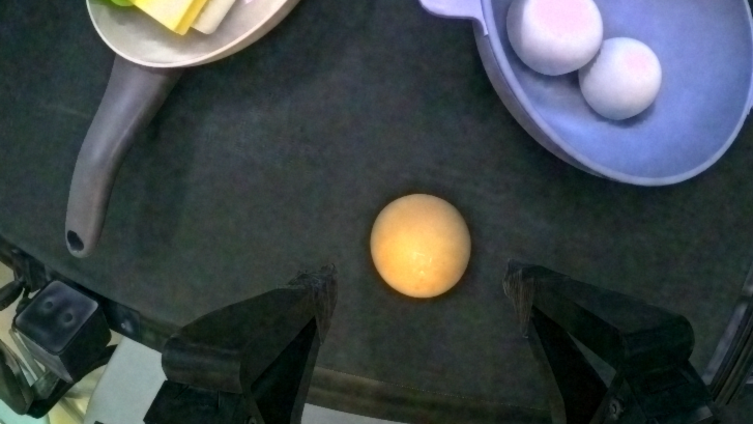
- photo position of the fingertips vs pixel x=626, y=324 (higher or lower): higher
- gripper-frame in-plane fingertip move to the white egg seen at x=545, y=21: right 1.7 in, then up 3.7 in
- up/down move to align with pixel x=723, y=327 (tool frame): down 2.6 in
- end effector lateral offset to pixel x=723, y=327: right 8.1 in
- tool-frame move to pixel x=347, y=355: left 1.3 in, then down 2.3 in, then forward 0.3 in
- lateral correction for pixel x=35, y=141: left
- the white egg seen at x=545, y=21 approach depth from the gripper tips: 0.7 in
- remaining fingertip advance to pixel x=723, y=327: 0.3 in
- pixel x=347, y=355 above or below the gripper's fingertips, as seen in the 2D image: below
